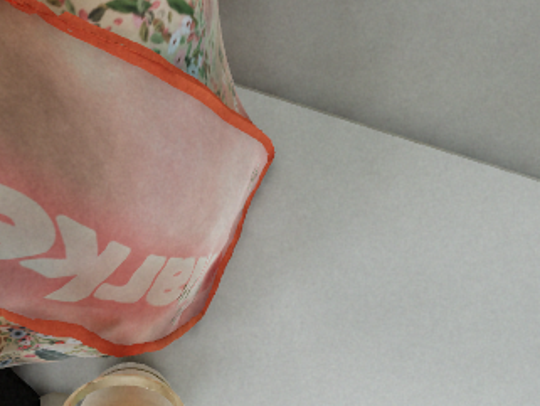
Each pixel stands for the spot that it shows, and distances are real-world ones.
From the spot at (x=485, y=226) to the spot at (x=301, y=233) it is 190 millimeters.
The distance between the lens and the spot at (x=14, y=238) is 135 millimeters.
The z-distance from the camera to the spot at (x=24, y=63) is 131 millimeters.
The spot at (x=485, y=226) lies at roughly 507 millimeters from the camera.
